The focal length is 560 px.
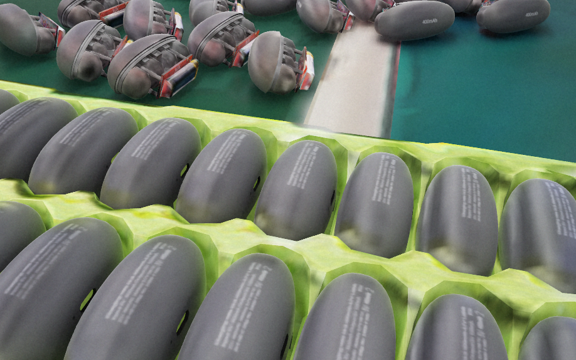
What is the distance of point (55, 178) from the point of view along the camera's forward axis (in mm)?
213

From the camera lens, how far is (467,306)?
0.529 ft

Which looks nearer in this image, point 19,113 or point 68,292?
point 68,292

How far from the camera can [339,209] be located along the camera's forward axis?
21.1 centimetres

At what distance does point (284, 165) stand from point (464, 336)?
0.094m

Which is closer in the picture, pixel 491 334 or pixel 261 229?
pixel 491 334

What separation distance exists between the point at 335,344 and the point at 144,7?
31.2 cm

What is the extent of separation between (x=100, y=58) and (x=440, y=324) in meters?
0.271

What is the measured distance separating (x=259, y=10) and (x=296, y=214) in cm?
29.0

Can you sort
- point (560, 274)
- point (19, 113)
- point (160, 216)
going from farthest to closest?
point (19, 113) > point (160, 216) > point (560, 274)

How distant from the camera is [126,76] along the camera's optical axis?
0.316 metres

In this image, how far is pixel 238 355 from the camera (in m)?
0.143

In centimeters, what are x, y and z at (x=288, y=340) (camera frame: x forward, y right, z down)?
(16.6, 0.0, 4.8)

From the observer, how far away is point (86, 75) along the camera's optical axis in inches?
13.19

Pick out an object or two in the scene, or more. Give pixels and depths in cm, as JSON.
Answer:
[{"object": "grey oval case", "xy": [257, 332], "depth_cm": 14.9}, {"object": "grey rounded casing", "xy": [86, 46], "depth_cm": 33.8}]

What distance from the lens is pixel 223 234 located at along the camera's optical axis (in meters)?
0.194

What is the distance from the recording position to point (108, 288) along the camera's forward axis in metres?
0.158

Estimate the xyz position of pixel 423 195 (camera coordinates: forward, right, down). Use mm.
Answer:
(235, 56, 6)
